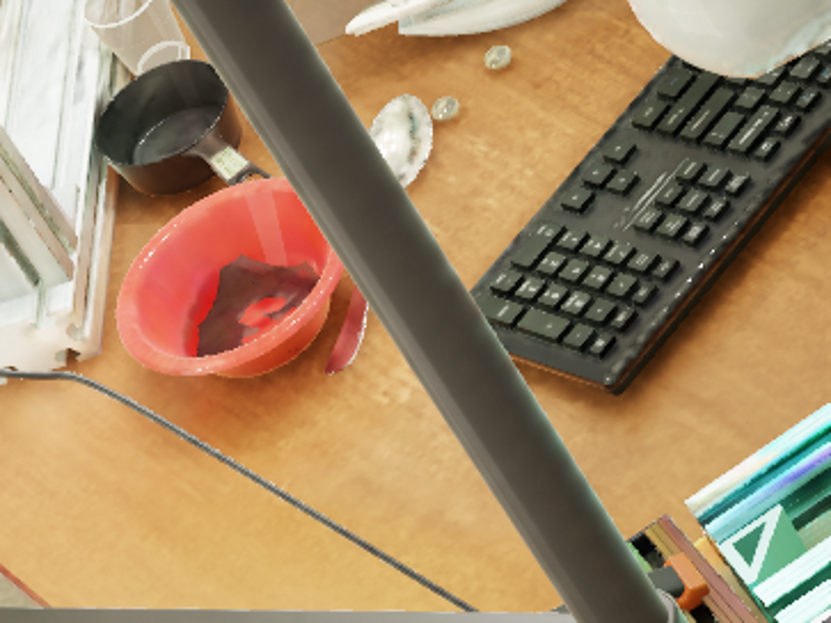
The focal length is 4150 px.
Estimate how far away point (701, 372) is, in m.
2.21
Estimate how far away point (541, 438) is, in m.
1.58
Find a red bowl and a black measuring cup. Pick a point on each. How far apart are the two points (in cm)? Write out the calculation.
Red bowl: at (278, 266), depth ≈ 241.0 cm
Black measuring cup: at (163, 129), depth ≈ 255.4 cm
Offset across the image ≈ 11.2 cm
Depth offset = 255.4 - 241.0 = 14.4 cm
Straight-line distance = √(offset across the image² + depth offset²) = √(11.2² + 14.4²) = 18.2 cm
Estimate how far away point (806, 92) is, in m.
2.28
